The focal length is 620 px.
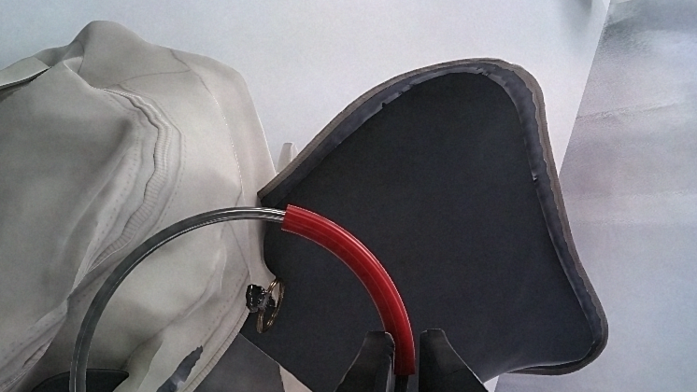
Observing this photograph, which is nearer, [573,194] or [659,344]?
[659,344]

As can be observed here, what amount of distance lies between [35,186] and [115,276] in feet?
0.465

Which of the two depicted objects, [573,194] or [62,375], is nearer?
[62,375]

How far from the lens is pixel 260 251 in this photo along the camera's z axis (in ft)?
1.094

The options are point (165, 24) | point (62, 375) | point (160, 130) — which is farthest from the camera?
point (165, 24)

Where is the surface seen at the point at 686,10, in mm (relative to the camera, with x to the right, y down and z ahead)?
(612, -336, 1076)

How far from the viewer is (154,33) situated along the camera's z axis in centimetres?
44.5

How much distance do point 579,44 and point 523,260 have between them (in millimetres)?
748

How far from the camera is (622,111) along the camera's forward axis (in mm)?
1009

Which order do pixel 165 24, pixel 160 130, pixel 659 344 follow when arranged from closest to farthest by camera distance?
pixel 160 130, pixel 165 24, pixel 659 344

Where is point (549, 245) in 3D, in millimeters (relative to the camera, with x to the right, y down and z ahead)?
(139, 34, 418)

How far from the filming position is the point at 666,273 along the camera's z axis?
2.576 feet

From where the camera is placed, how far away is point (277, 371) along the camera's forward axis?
0.456 meters

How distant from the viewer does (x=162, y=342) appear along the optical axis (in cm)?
24.0

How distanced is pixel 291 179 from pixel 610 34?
1024 millimetres

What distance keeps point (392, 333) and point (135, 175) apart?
0.130 metres

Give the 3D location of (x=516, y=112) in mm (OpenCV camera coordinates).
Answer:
(91, -45, 327)

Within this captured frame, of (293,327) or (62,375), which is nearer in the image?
(62,375)

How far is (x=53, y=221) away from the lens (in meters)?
0.255

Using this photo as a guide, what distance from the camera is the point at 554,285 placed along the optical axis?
43.8 centimetres

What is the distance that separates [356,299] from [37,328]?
179mm

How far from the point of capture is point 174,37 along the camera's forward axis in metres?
0.456

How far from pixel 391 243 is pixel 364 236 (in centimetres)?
1.8
